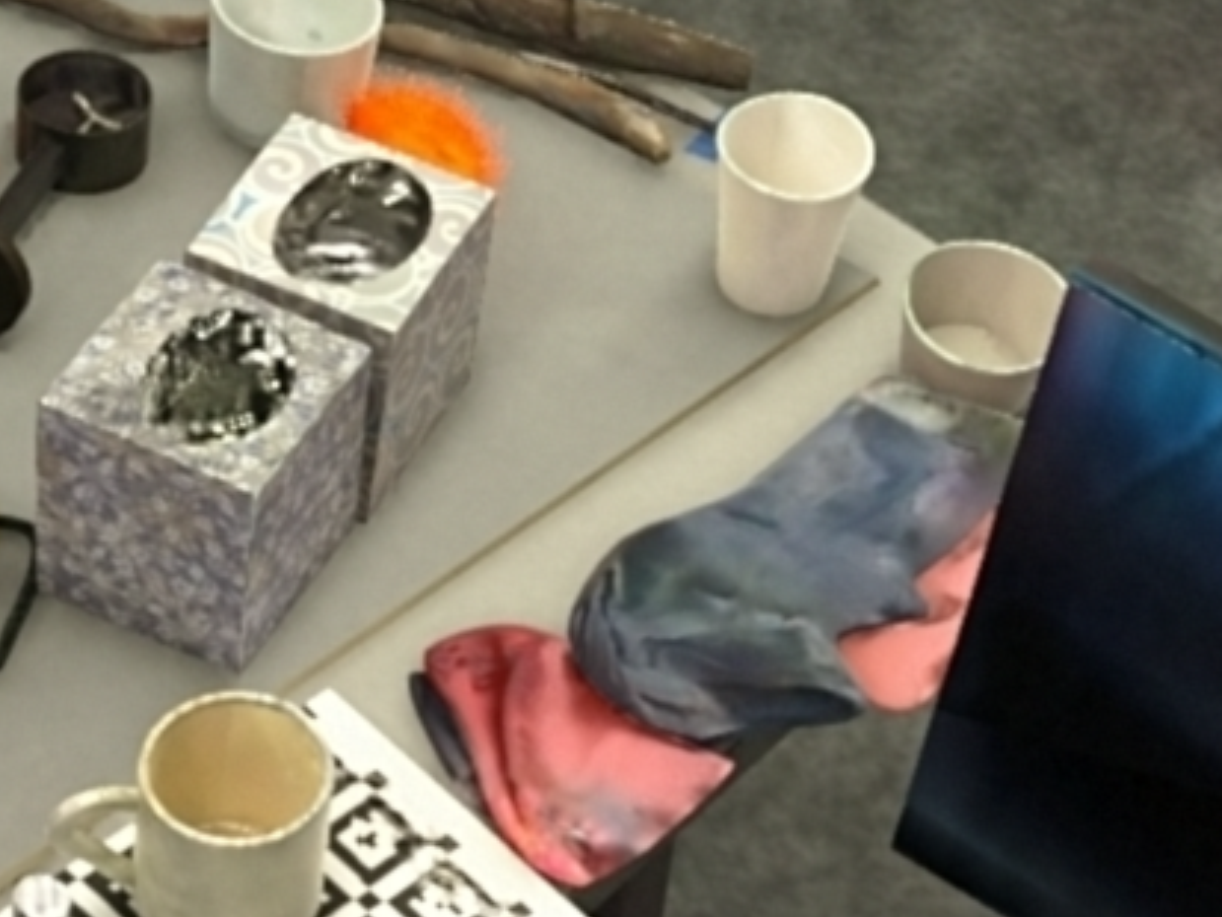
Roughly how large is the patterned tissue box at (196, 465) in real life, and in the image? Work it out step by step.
Real span ≈ 16.9 cm
Opposite edges: (124, 628), (269, 303)
Span in pixels = √((269 - 124)² + (628 - 303)²) = 356 px
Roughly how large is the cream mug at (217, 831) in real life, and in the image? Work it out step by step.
Real span ≈ 11.8 cm
Opposite edges: (139, 910), (319, 731)
Span in pixels = √((319 - 139)² + (910 - 731)²) = 254 px
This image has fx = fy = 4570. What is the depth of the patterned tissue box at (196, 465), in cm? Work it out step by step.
Distance = focal length × real span / span in pixels = 4570 × 16.9 / 356 = 216.9 cm
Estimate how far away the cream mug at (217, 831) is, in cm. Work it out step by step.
Distance = focal length × real span / span in pixels = 4570 × 11.8 / 254 = 212.3 cm
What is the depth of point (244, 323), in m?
2.12
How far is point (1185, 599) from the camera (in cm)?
173.3
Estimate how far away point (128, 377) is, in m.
2.09
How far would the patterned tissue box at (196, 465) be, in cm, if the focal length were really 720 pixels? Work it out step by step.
Distance = focal length × real span / span in pixels = 720 × 16.9 / 356 = 34.2 cm
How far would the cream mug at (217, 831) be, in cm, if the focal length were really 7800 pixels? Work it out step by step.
Distance = focal length × real span / span in pixels = 7800 × 11.8 / 254 = 362.4 cm
